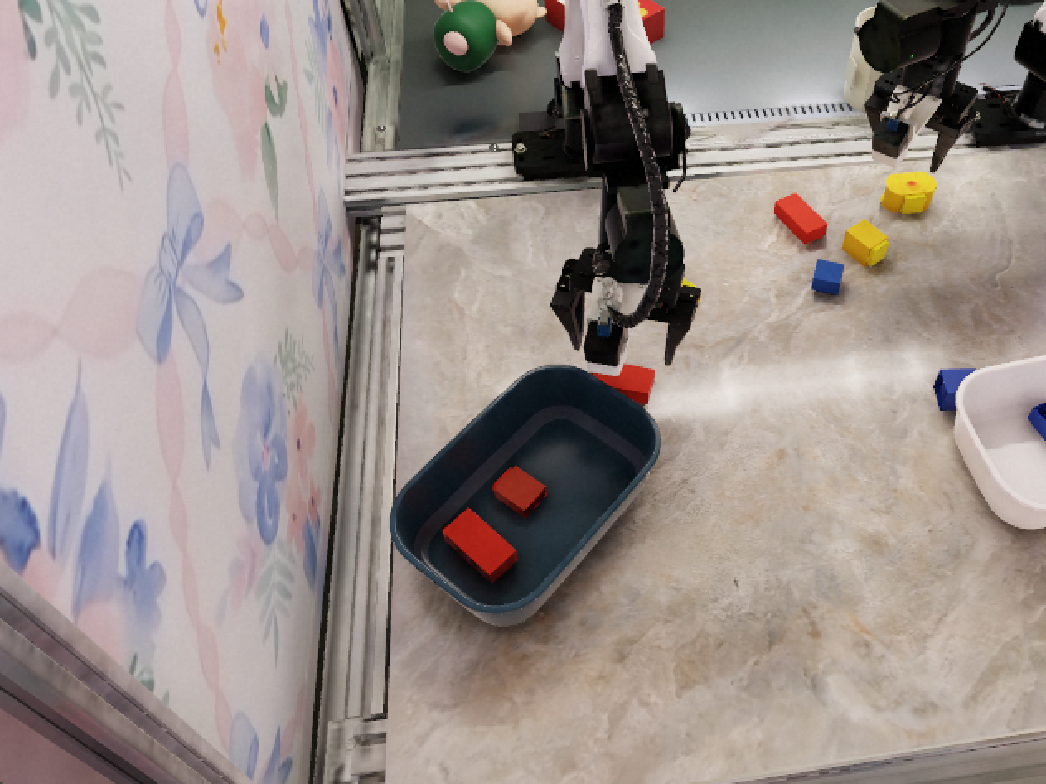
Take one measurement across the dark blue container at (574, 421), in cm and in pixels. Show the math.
Actual span ≈ 24.7 cm
Edges: (437, 586), (611, 387)
Span in pixels = sqrt((611 - 437)^2 + (586 - 387)^2) = 264 px
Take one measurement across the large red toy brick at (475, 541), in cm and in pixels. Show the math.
Actual span ≈ 6.7 cm
Edges: (453, 520), (506, 570)
Span in pixels = sqrt((506 - 453)^2 + (570 - 520)^2) = 73 px
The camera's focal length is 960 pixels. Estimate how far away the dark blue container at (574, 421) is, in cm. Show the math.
Distance from the camera = focal length * actual span / span in pixels = 960 * 24.7 / 264 = 89.8 cm
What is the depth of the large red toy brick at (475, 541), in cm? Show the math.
Distance from the camera = focal length * actual span / span in pixels = 960 * 6.7 / 73 = 88.1 cm
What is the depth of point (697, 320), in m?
1.082
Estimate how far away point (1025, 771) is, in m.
0.857
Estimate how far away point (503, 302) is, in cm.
109.1
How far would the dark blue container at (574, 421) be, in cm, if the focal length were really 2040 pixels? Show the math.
Distance from the camera = focal length * actual span / span in pixels = 2040 * 24.7 / 264 = 190.9 cm
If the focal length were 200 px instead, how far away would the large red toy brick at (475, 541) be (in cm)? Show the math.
Distance from the camera = focal length * actual span / span in pixels = 200 * 6.7 / 73 = 18.4 cm
